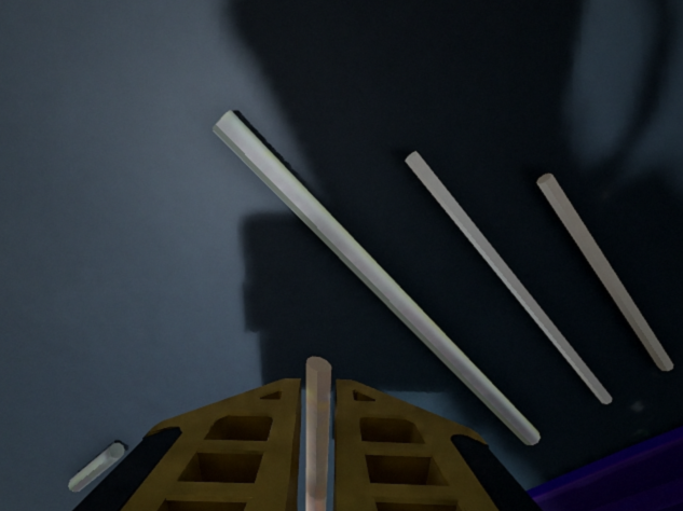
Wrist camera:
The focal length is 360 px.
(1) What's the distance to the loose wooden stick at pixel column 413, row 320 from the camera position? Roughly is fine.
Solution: around 5in
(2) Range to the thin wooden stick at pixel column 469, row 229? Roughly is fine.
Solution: around 4in
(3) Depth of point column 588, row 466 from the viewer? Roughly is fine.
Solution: around 6in
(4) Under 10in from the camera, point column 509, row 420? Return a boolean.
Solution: true
